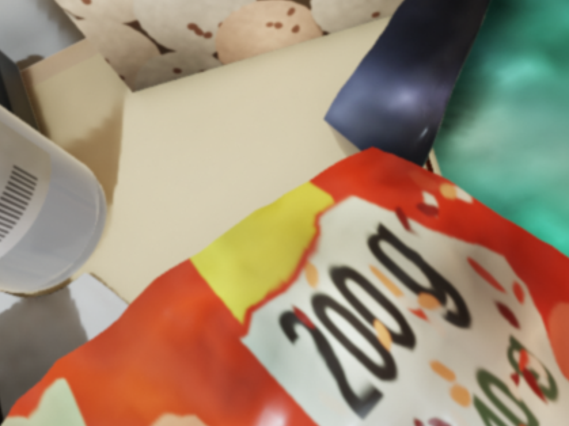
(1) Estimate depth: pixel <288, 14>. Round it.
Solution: It's about 9 in away.
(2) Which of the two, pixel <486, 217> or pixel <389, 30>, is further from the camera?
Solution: Pixel <389, 30>, by depth.
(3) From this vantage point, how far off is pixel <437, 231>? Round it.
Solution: Looks like 5 in.
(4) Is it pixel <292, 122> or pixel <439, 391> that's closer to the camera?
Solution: It looks like pixel <439, 391> is nearer.
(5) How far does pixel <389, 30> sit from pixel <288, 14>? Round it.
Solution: I get 3 in.
